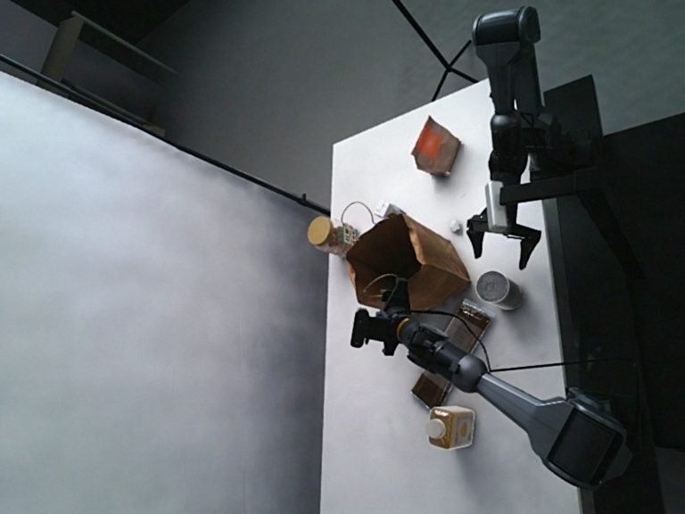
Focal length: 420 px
what is distance of the brown paper bag near 380,269 to the camera
No need to be exact.

About 123 cm

What's the depth to the spot at pixel 585,121? No need to be exact.

About 107 cm

Find the distance between the cylindrical container near 498,294 and the camera. No need to be exact.

About 95 cm

